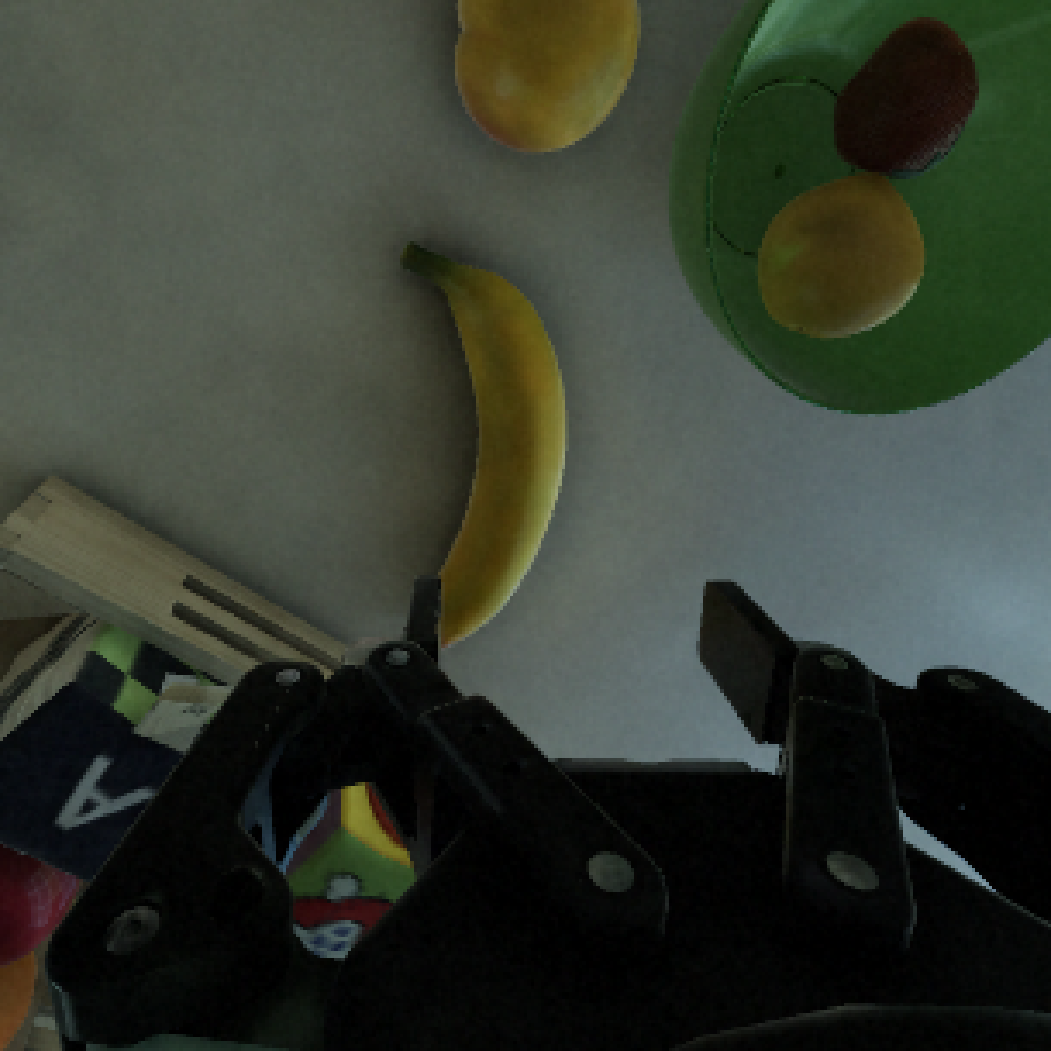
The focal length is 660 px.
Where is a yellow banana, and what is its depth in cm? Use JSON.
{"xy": [504, 484], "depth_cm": 26.3}
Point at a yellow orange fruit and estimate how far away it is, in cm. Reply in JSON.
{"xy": [553, 5], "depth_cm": 18.3}
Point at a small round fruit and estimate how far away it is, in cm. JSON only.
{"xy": [825, 242], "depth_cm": 23.4}
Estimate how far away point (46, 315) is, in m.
0.247
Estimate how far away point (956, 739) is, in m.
0.111
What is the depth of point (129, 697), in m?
0.231
